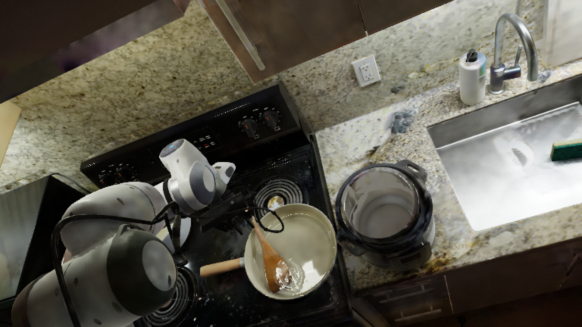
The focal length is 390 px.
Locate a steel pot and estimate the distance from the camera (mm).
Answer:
(367, 216), 1177 mm

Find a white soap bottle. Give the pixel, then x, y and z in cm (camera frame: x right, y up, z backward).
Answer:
[470,84], at (55.2, 24.4, -120.2)

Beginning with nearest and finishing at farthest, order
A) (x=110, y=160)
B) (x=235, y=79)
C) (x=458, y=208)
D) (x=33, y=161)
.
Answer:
(x=458, y=208)
(x=235, y=79)
(x=110, y=160)
(x=33, y=161)

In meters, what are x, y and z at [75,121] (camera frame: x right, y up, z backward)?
(-0.701, 0.137, -1.270)

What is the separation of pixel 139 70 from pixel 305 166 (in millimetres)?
606

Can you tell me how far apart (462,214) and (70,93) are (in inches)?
47.72

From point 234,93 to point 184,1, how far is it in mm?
646

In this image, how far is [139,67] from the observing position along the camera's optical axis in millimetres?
1136

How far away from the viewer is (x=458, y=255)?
1.06m

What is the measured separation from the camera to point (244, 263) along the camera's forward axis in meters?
1.18

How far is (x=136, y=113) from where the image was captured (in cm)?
127.7

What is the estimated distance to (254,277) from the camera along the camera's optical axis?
1.16 m

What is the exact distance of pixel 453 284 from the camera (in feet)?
4.28

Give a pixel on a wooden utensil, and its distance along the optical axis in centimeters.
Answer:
(268, 258), 117.6 centimeters

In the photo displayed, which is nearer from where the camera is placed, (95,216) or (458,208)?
(95,216)

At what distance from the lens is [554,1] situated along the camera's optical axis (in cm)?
108.8

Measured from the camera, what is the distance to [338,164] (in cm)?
136.4

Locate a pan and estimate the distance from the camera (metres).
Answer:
(314, 231), 1.176 metres

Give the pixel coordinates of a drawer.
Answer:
(434, 308)

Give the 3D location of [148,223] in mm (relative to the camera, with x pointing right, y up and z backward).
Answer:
(-204, -86, -560)

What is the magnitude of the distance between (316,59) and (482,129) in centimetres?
64.0

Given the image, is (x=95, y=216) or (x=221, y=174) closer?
(x=95, y=216)
